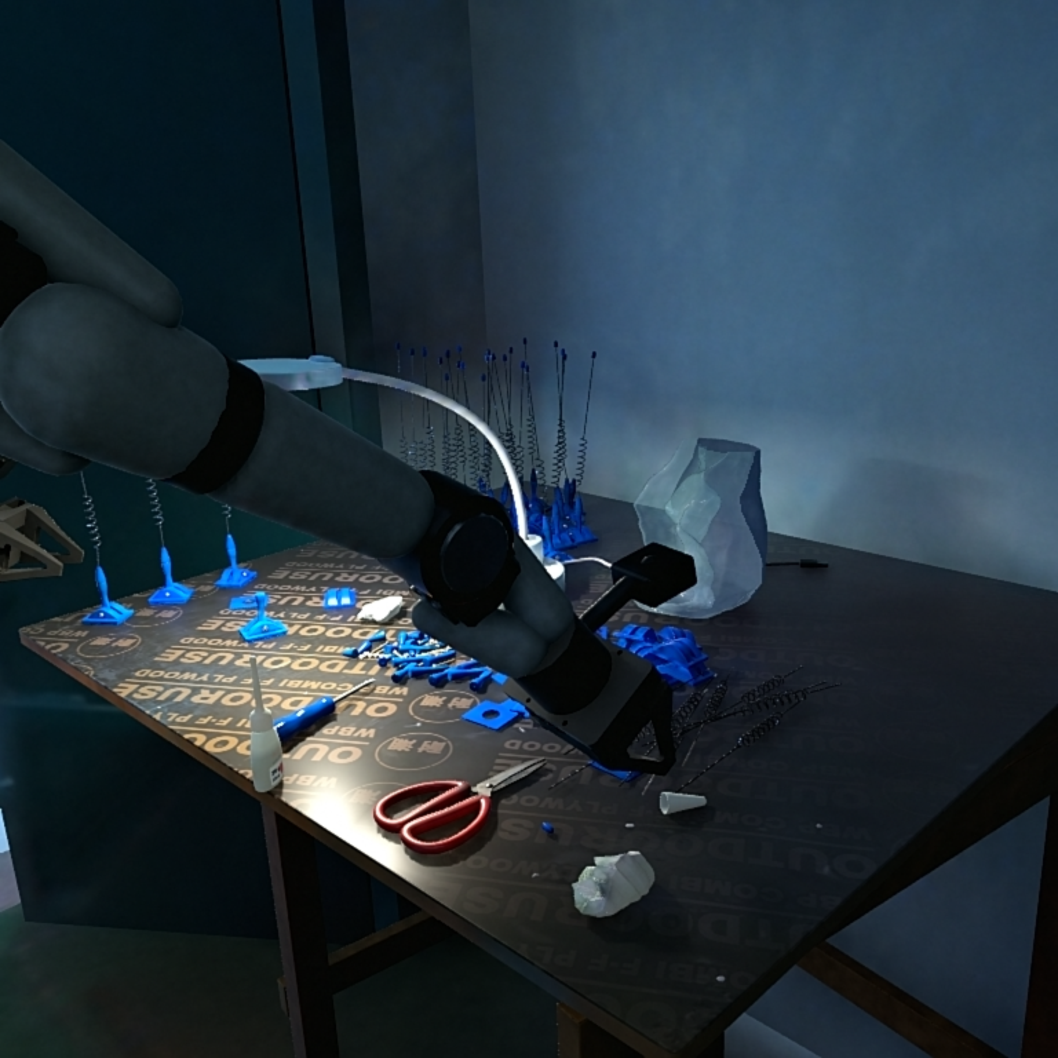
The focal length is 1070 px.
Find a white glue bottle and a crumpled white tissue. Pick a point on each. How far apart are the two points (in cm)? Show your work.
White glue bottle: at (267, 759), depth ≈ 82.9 cm
Crumpled white tissue: at (621, 890), depth ≈ 67.8 cm
Offset in the image plane ≈ 26.6 cm
Depth offset = 82.9 − 67.8 = 15.1 cm
Straight-line distance = √(offset in the image plane² + depth offset²) = √(26.6² + 15.1²) = 30.6 cm
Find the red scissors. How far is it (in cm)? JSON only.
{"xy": [418, 817], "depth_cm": 77.6}
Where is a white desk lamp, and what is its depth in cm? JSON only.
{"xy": [317, 378], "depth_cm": 98.5}
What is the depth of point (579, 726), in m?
0.660
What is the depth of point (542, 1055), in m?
1.623
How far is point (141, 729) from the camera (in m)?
1.801
